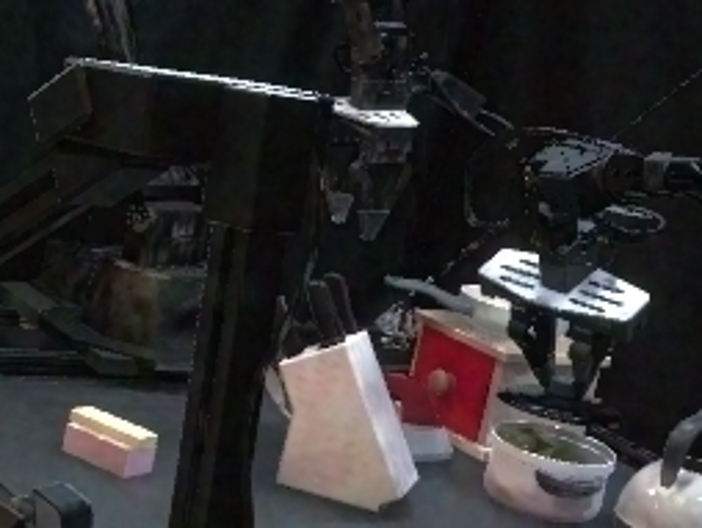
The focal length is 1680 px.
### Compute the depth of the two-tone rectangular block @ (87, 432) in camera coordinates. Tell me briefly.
I'd estimate 1.37 m.

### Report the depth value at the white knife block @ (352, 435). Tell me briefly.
I'd say 1.39 m.

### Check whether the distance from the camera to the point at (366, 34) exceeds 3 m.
no

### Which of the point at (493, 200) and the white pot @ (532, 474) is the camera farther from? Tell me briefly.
The more distant is the point at (493, 200).

